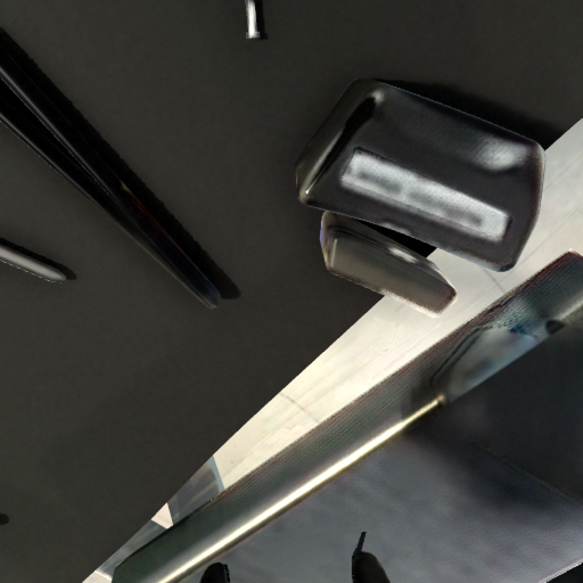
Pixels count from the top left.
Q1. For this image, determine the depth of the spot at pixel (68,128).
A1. 5.5 inches

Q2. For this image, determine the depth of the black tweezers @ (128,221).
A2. 5.9 inches

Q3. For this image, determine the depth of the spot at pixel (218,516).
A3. 7.5 inches

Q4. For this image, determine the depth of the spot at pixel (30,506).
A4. 8.0 inches

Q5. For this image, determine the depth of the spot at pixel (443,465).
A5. 6.6 inches

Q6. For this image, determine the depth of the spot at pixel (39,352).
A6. 6.9 inches

